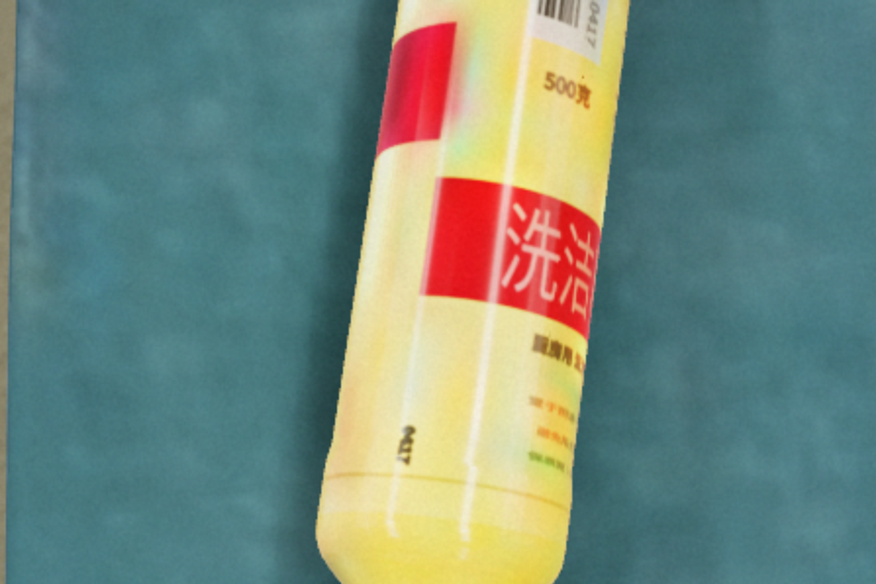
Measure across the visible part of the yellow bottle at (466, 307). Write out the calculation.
Real size ≈ 5.7 cm
Opposite edges: (354, 294), (589, 322)
Size in pixels = sqrt((589 - 354)^2 + (322 - 294)^2) = 237 px
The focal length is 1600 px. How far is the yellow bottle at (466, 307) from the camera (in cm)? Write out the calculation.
Depth = focal length * real size / size in pixels = 1600 * 5.7 / 237 = 38.5 cm
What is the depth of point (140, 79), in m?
0.440
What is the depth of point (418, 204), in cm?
38.0
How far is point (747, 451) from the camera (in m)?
0.432
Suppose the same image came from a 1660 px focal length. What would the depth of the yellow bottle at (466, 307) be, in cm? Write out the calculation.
Depth = focal length * real size / size in pixels = 1660 * 5.7 / 237 = 39.9 cm
